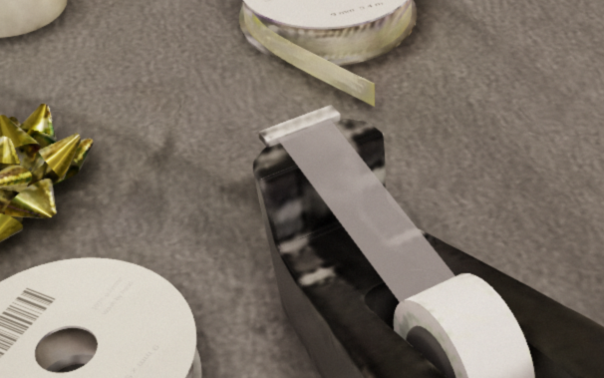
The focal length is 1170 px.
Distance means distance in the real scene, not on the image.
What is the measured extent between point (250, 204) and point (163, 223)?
0.03 meters

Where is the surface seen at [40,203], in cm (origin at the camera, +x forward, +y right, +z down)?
(42.9, -9.5, 0.5)

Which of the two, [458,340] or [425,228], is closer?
[458,340]

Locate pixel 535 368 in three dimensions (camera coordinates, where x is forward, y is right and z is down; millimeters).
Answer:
(316, 63, 49)

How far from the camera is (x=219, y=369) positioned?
386mm

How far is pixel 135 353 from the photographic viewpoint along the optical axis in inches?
14.49

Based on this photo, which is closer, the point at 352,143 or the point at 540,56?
the point at 352,143

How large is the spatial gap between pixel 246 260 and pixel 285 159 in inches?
2.82

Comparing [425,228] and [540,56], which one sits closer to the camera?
[425,228]

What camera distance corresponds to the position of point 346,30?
0.50m

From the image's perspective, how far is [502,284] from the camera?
0.34m

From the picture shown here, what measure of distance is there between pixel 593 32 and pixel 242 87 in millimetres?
160

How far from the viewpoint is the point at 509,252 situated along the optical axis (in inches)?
16.59

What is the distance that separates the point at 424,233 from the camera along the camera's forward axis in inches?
14.57

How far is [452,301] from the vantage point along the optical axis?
0.31m

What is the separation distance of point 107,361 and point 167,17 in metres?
0.23

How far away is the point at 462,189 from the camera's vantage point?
44.8cm
